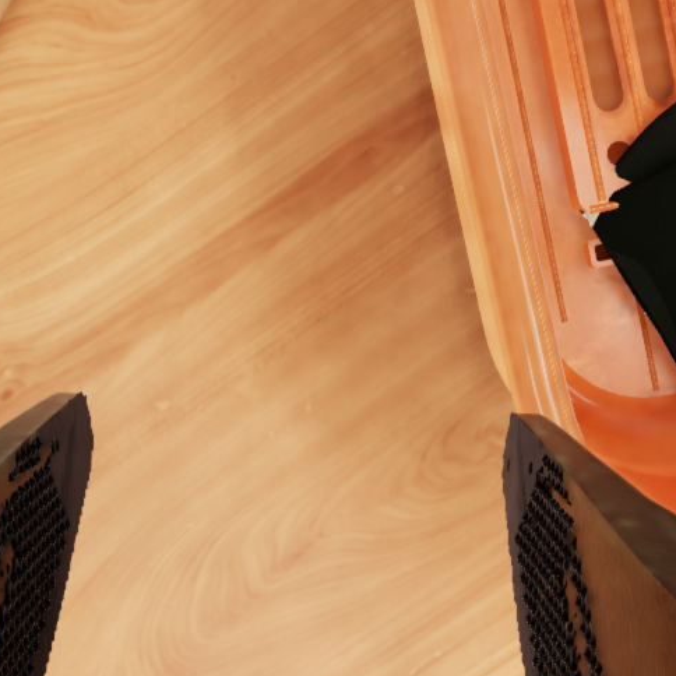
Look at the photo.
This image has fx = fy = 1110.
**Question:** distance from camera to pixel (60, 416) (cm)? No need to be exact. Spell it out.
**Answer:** thirteen centimetres

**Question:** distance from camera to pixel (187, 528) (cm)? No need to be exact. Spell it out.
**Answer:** thirty-seven centimetres

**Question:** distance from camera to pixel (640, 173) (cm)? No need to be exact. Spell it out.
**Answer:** thirty-four centimetres

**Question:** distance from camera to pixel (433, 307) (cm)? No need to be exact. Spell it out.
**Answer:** thirty-six centimetres

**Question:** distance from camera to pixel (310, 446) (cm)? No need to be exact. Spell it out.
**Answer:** thirty-seven centimetres

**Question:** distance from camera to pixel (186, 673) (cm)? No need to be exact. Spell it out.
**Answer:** thirty-seven centimetres

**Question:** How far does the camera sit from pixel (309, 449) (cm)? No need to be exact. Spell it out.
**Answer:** thirty-seven centimetres

